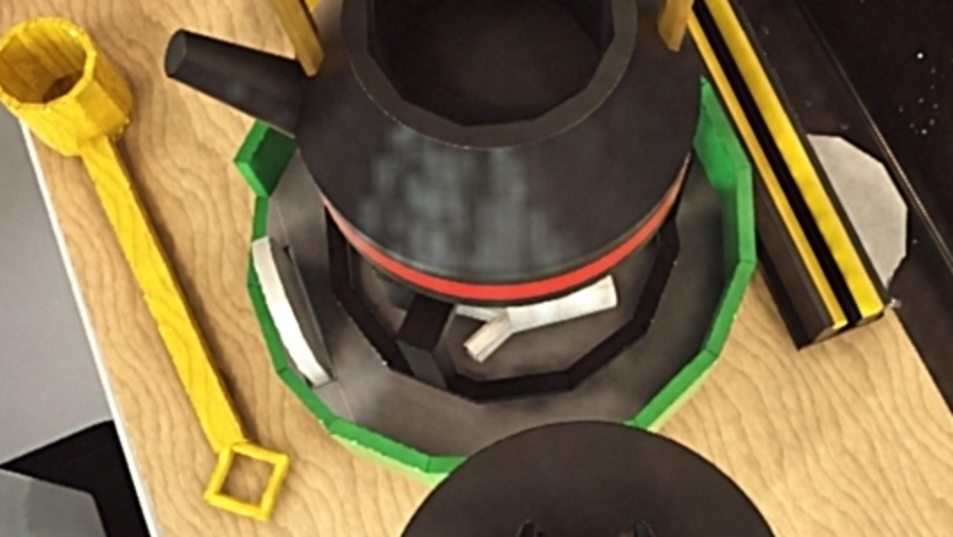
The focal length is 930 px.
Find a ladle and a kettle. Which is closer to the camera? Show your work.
Ladle: pixel (48, 96), depth ≈ 36.7 cm
Kettle: pixel (565, 121), depth ≈ 19.5 cm
Depths: 19.5 < 36.7
Closer: kettle
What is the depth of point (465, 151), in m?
0.194
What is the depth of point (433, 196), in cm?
20.2
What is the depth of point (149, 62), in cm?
37.5
